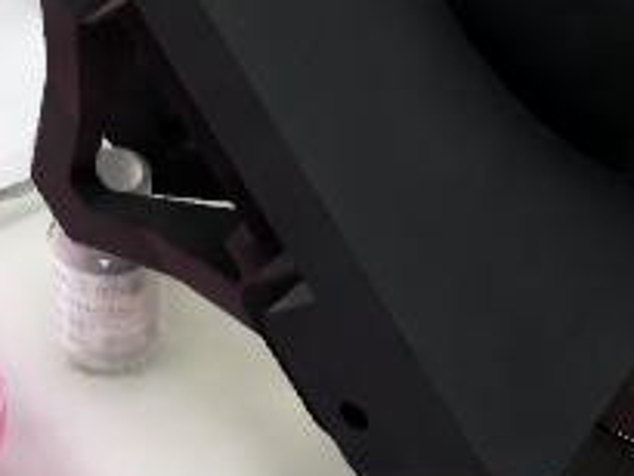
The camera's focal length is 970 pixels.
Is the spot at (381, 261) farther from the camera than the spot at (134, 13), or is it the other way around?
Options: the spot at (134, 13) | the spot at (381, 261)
the spot at (134, 13)

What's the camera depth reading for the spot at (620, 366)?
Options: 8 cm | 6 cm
8 cm

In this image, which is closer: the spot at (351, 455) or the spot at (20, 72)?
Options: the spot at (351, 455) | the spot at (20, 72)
the spot at (351, 455)

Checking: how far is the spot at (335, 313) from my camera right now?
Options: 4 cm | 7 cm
7 cm

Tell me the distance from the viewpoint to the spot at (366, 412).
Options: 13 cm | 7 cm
7 cm

